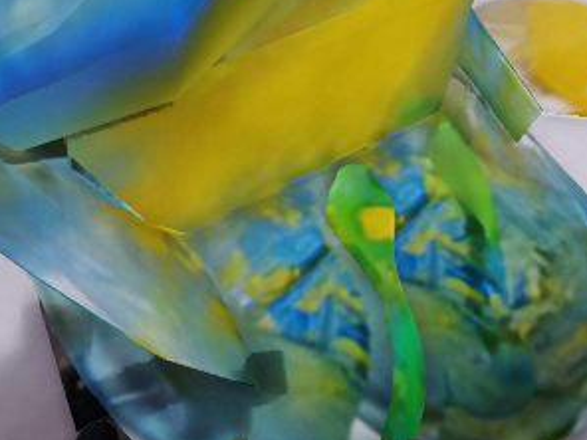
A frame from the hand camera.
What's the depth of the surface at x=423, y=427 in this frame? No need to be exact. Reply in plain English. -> Seen from the camera, the surface at x=423, y=427 lies at a depth of 22 centimetres.
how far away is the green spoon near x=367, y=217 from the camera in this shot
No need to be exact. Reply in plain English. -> From the lens, the green spoon near x=367, y=217 is about 26 centimetres away.
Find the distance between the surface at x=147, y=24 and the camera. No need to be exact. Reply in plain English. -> The depth of the surface at x=147, y=24 is 9 centimetres.
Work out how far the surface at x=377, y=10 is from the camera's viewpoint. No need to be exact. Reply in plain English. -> The range from the camera to the surface at x=377, y=10 is 19 centimetres.
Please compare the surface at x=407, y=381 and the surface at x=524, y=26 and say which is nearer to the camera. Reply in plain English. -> From the camera's viewpoint, the closer of the surface at x=407, y=381 and the surface at x=524, y=26 is the surface at x=407, y=381.
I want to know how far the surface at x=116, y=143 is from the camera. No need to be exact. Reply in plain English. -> The z-distance from the camera to the surface at x=116, y=143 is 19 centimetres.
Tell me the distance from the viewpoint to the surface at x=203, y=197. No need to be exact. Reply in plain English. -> The camera is separated from the surface at x=203, y=197 by 25 centimetres.
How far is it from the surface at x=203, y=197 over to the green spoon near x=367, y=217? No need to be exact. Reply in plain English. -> The estimated distance from the green spoon near x=367, y=217 to the surface at x=203, y=197 is 10 centimetres.
